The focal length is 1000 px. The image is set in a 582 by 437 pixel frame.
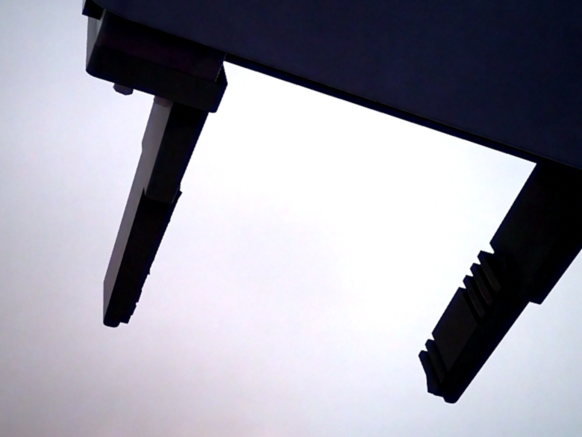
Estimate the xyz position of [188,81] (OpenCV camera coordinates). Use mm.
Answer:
(-19, -26, 190)

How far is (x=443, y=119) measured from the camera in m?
0.198

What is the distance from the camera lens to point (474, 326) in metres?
0.249

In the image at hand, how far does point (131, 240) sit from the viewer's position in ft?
0.722

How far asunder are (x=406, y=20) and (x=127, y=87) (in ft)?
0.174

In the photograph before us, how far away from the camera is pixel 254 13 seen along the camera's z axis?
180 millimetres

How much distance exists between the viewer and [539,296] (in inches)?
9.46

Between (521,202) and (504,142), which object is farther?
(521,202)

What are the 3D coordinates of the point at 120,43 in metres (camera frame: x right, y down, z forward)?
(-0.031, -0.032, 0.184)

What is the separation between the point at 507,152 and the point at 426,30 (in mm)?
41

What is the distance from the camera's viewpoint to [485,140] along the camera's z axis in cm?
21.3

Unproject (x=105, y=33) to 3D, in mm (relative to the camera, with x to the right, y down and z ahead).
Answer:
(-34, -33, 183)

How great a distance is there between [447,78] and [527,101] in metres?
0.018

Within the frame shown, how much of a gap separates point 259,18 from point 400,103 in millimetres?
33

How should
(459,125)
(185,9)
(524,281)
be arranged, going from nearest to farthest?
(185,9) < (459,125) < (524,281)

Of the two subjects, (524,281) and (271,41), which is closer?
(271,41)

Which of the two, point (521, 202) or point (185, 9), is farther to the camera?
point (521, 202)

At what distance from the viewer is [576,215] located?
0.751ft

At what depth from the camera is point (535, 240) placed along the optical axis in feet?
0.790

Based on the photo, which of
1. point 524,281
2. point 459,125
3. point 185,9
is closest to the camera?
point 185,9

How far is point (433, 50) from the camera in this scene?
0.189 meters

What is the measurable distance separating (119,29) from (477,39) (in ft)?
0.218

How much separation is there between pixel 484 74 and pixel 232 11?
51 millimetres
